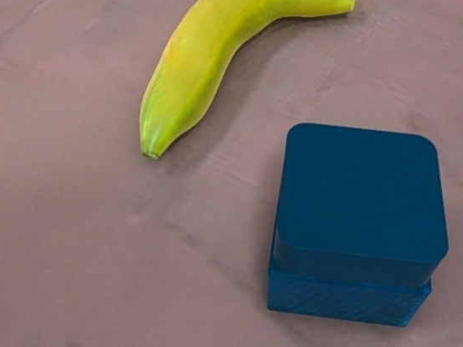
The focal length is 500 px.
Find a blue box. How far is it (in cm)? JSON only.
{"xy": [361, 240], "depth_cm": 18.3}
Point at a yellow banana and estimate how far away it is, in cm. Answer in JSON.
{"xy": [173, 84], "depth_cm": 26.4}
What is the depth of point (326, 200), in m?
0.193
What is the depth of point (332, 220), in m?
0.188
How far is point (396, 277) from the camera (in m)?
0.191
